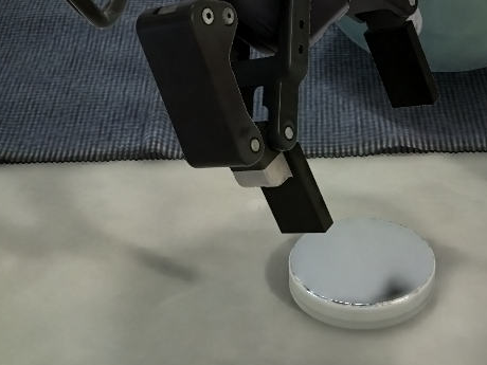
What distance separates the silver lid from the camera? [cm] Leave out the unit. 51.0
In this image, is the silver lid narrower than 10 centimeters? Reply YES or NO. YES
